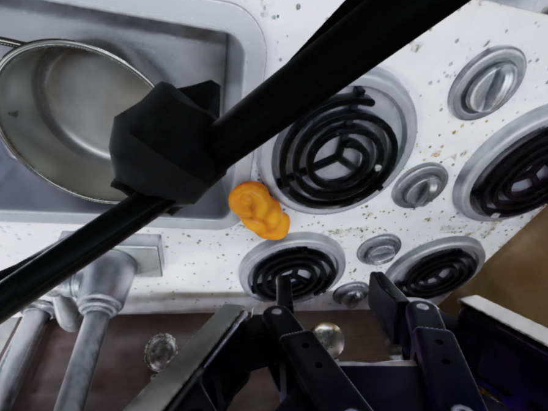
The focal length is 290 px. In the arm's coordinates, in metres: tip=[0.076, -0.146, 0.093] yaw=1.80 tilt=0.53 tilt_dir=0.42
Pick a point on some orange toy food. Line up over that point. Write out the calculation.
Orange toy food: pixel (274, 221)
Where the gripper would land: (292, 172)
Error right in the image ≈ -0.018 m
Error up in the image ≈ -0.045 m
Image right, in the arm's axes = (cos(yaw), sin(yaw)) = (cos(1.80), sin(1.80)) = (-0.227, 0.974)
Image up, in the arm's axes = (-sin(yaw), cos(yaw)) = (-0.974, -0.227)
Move = error right * image right + error up * image up = -0.018 * (-0.227, 0.974) + (-0.045) * (-0.974, -0.227) = (0.048, -0.007) m
Target = tip + move = (0.076, -0.146) + (0.048, -0.007) = (0.124, -0.153) m
Distance to move = sqrt(0.048^2 + (-0.007)^2) = 0.049 m
Lined up already (within 0.02 m)? 0.049 >= 0.02, so no
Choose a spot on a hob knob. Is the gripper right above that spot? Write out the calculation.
Hob knob: pixel (378, 253)
Where the gripper would land: (292, 172)
Error right in the image ≈ 0.108 m
Error up in the image ≈ -0.128 m
Image right, in the arm's axes = (cos(yaw), sin(yaw)) = (cos(1.80), sin(1.80)) = (-0.227, 0.974)
Image up, in the arm's axes = (-sin(yaw), cos(yaw)) = (-0.974, -0.227)
Move = error right * image right + error up * image up = 0.108 * (-0.227, 0.974) + (-0.128) * (-0.974, -0.227) = (0.100, 0.134) m
Target = tip + move = (0.076, -0.146) + (0.100, 0.134) = (0.176, -0.012) m
Distance to move = sqrt(0.100^2 + 0.134^2) = 0.167 m
Lined up (within 0.02 m)? 0.167 >= 0.02, so no
